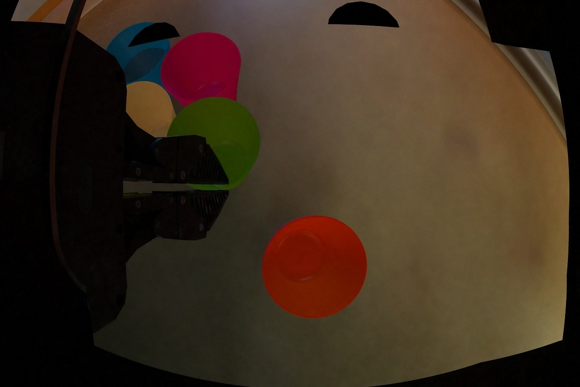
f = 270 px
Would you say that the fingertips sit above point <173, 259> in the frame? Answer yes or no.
yes
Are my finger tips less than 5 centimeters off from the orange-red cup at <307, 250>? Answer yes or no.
no
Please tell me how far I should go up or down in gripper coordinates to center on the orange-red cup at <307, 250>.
down 6.6 centimeters
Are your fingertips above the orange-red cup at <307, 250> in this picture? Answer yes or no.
yes
